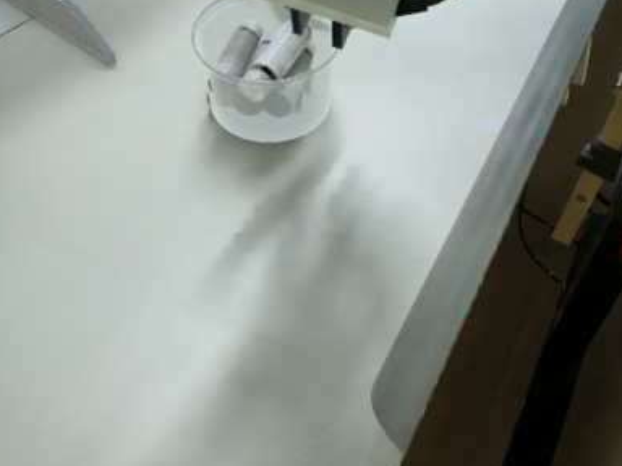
camera to the point at (4, 93) distance pls
Options: 32.4 centimetres | 16.2 centimetres | 130.7 centimetres | 65.1 centimetres
65.1 centimetres
Need to know the nearer one: the small bottle at pixel (281, 59) or the point at (553, 277).
Options: the small bottle at pixel (281, 59) | the point at (553, 277)
the small bottle at pixel (281, 59)
How far from the camera would you say the point at (47, 384) is?
Options: 19.2 centimetres | 12.0 centimetres | 30.5 centimetres | 48.7 centimetres
48.7 centimetres
Does the point at (467, 254) or the point at (517, 261) sit farther from the camera?
Options: the point at (517, 261) | the point at (467, 254)
the point at (517, 261)
The point at (258, 62) closer than 100 centimetres to the lens?
Options: Yes | No
Yes
